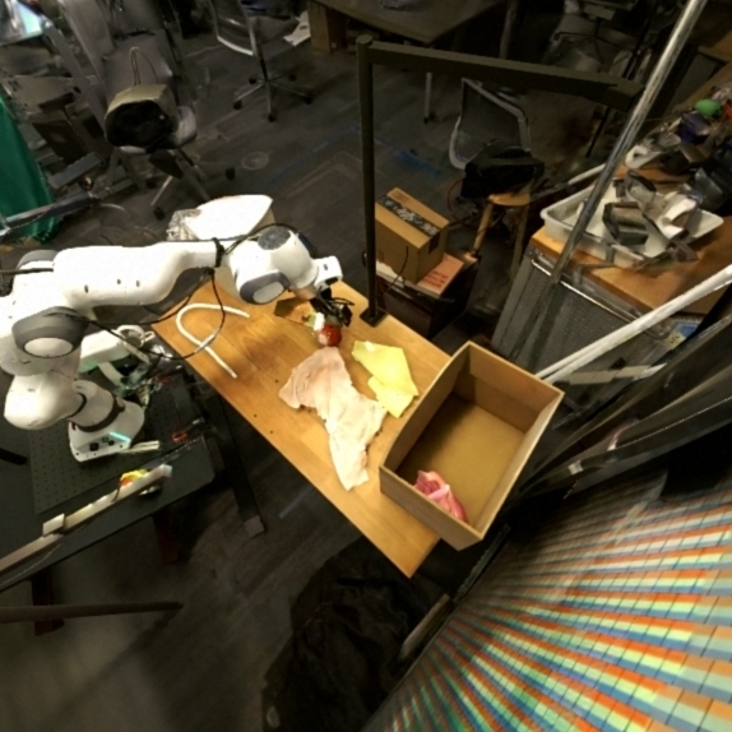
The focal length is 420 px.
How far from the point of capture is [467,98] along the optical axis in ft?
6.67

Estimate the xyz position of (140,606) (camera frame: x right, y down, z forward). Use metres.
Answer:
(-0.817, 0.870, 1.563)

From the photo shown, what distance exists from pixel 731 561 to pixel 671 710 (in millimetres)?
196

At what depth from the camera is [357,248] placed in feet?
9.25

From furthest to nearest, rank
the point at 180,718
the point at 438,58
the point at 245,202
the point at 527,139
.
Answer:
the point at 527,139
the point at 180,718
the point at 245,202
the point at 438,58

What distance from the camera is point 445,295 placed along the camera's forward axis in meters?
2.15

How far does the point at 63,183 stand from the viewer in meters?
1.12

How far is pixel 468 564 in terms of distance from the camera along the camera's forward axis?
1905mm

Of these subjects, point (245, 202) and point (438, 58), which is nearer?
point (438, 58)

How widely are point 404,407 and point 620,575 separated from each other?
68.7 cm

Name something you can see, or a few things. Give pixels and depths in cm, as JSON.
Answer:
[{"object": "pale pink cloth", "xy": [323, 376], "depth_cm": 132.8}, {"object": "cardboard box", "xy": [454, 434], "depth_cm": 126.6}, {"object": "yellow towel", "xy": [392, 388], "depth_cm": 133.3}]

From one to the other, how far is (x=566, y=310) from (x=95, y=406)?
1.65m

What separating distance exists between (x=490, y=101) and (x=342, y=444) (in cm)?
179.3

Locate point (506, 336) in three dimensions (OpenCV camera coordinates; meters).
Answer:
(0.709, -0.155, 2.078)

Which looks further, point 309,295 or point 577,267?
point 577,267

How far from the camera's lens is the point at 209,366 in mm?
1420

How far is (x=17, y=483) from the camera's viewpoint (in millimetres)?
1328

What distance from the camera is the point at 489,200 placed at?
1884 mm
